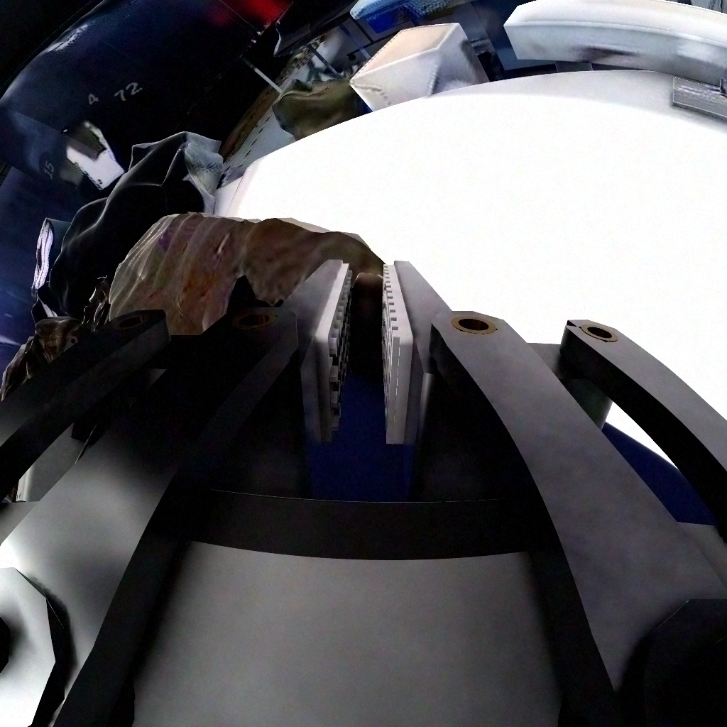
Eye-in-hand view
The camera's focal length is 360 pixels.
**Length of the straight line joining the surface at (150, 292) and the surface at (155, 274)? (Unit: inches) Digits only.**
0.9

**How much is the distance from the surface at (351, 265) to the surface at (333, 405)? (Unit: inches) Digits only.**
2.6

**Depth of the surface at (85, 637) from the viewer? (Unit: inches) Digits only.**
0.4

